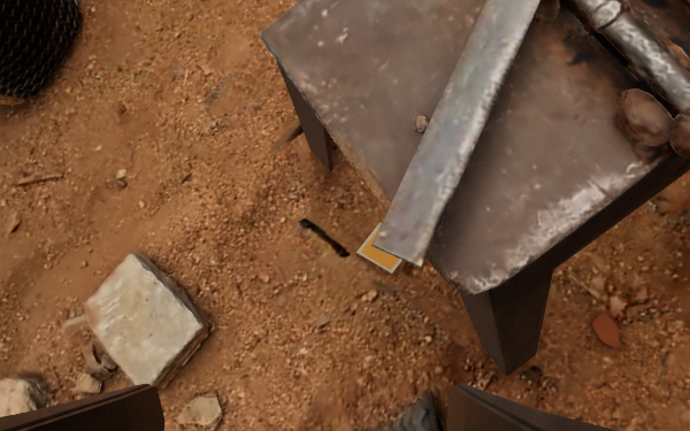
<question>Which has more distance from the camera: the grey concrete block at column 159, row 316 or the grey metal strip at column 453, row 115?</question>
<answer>the grey concrete block</answer>
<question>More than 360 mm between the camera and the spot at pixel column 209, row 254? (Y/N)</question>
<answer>Y</answer>
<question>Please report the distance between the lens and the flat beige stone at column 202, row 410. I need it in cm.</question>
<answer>69.3 cm</answer>
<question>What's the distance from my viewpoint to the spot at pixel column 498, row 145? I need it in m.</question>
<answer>0.269 m</answer>
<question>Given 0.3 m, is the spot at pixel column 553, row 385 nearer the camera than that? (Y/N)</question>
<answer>N</answer>
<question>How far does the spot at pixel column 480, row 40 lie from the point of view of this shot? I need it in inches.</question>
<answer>9.6 in</answer>
